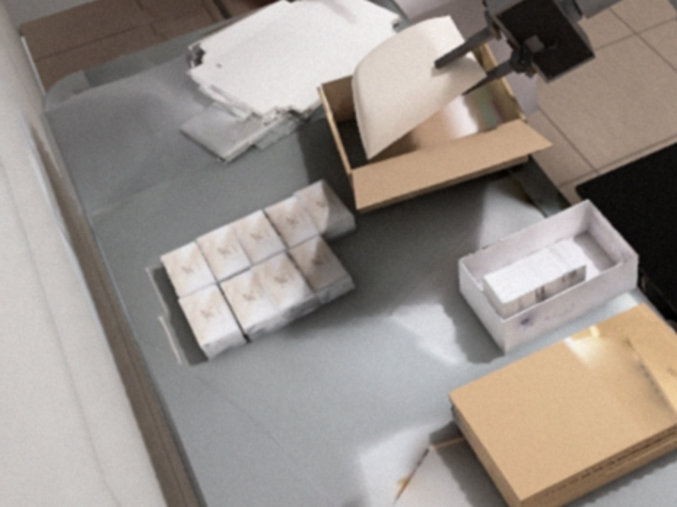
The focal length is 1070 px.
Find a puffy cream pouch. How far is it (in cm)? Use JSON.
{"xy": [384, 95], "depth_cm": 147.0}
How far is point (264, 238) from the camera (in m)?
1.473
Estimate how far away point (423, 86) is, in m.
1.449
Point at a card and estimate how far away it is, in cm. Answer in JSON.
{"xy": [318, 203], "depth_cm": 151.2}
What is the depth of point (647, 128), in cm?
292.9
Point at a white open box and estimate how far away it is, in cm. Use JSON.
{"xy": [591, 236], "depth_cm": 147.3}
